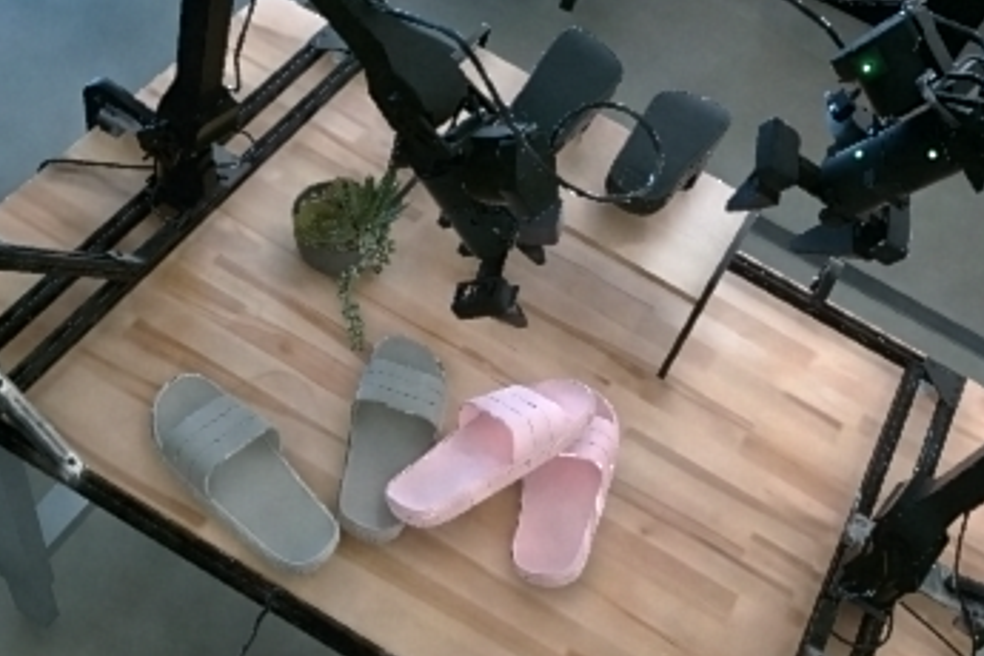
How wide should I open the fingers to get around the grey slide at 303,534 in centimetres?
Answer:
10.7
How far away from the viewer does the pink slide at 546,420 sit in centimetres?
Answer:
111.5
